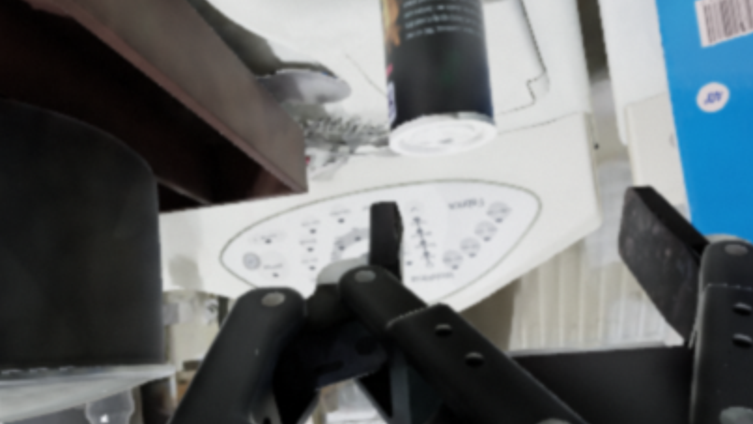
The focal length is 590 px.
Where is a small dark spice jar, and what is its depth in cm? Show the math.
Position in the image: (451, 55)
Edge pixels: (383, 32), (485, 24)
Apparent size = √((485 - 383)² + (32 - 24)²) = 102 px
Physical size ≈ 4.0 cm
Distance from the camera = focal length · physical size / apparent size = 590 · 4.0 / 102 = 23.1 cm
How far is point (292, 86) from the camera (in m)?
0.384
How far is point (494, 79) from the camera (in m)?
0.407
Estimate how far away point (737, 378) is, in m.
0.085
